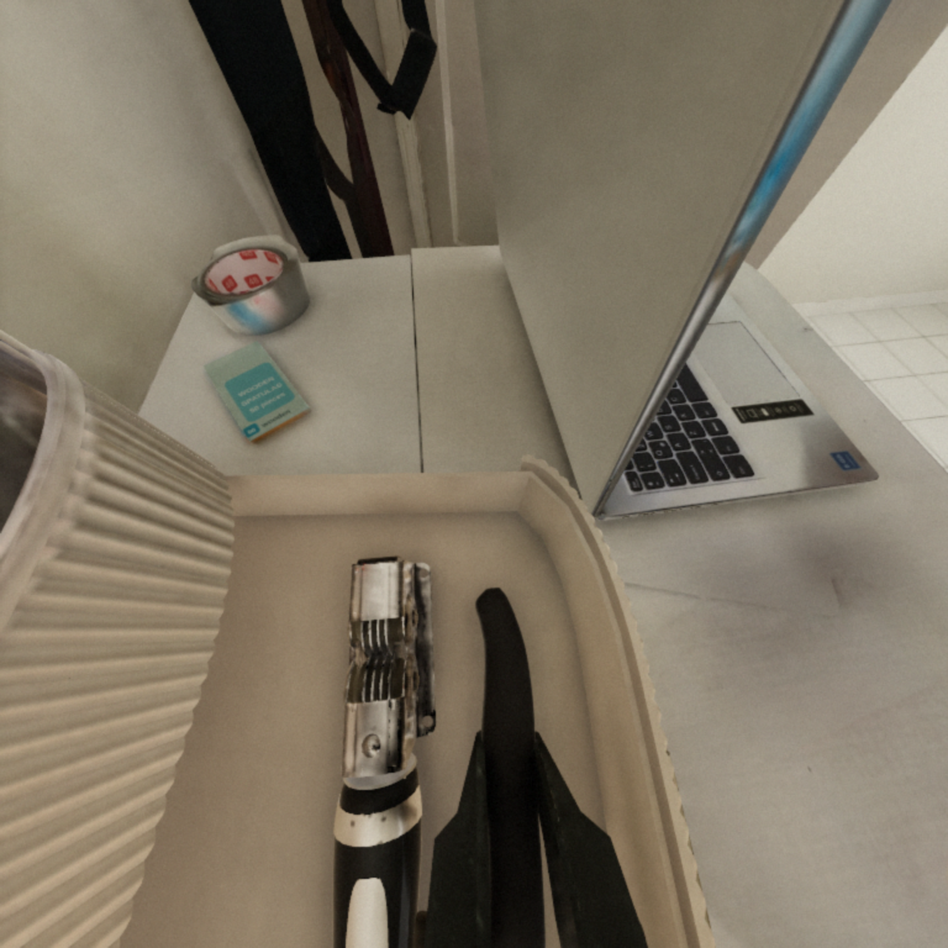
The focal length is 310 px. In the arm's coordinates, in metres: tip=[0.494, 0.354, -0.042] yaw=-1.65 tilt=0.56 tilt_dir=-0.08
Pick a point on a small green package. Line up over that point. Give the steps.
Small green package: pixel (241, 390)
Spot straight below the gripper: (501, 718)
Offset right in the picture ≈ -0.235 m
Offset up in the picture ≈ 0.236 m
Picture right, in the arm's axes = (cos(yaw), sin(yaw)) = (cos(-1.65), sin(-1.65)) = (-0.079, -0.997)
Picture up, in the arm's axes = (-sin(yaw), cos(yaw)) = (0.997, -0.079)
Move = offset right × picture right + offset up × picture up = -0.235 × (-0.079, -0.997) + 0.236 × (0.997, -0.079) = (0.254, 0.216) m
New position = tip + move = (0.494, 0.354) + (0.254, 0.216) = (0.748, 0.570) m
Distance to move = √(0.254² + 0.216²) = 0.333 m
Lined up to begin with (within 0.02 m)? 0.333 ≥ 0.02, so no
